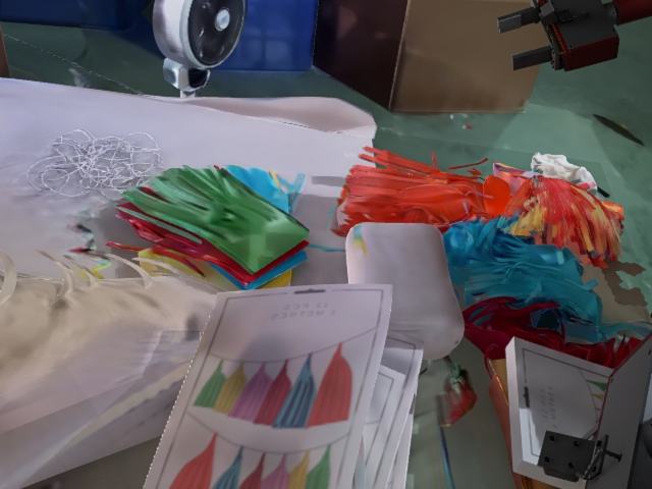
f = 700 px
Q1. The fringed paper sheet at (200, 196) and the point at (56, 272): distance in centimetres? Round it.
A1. 21

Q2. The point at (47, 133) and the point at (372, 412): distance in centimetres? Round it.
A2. 73

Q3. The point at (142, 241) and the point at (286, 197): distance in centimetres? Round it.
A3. 22

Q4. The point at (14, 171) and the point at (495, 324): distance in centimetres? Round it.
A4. 70

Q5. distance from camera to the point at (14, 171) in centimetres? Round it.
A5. 100

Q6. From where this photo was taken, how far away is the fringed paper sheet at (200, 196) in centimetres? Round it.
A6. 96

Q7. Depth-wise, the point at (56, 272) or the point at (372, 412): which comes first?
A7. point at (372, 412)

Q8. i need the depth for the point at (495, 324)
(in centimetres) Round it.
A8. 82

